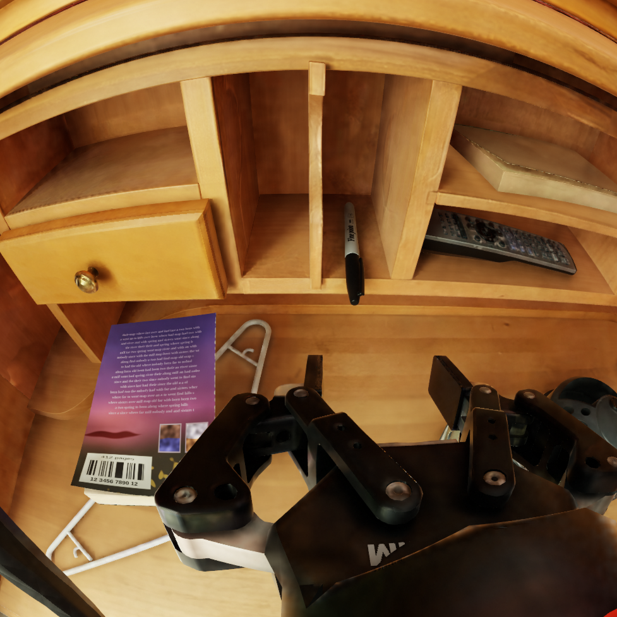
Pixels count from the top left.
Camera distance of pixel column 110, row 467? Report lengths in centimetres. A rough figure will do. about 19 cm
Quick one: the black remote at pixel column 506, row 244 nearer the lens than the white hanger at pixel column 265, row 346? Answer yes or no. yes
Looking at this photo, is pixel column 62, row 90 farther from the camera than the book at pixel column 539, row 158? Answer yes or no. no
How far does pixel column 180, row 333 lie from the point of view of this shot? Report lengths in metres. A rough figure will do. about 0.28 m
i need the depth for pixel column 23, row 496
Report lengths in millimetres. about 264 mm
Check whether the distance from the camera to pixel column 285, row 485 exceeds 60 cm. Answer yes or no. no
